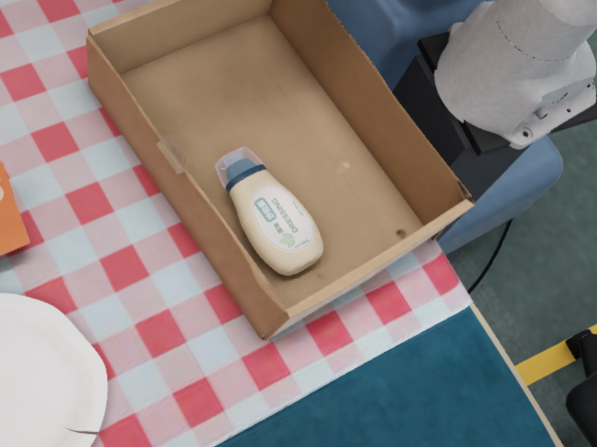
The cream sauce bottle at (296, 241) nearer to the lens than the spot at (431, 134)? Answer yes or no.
yes
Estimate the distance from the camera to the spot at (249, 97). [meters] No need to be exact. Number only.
1.12
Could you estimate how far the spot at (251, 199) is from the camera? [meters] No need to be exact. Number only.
1.02
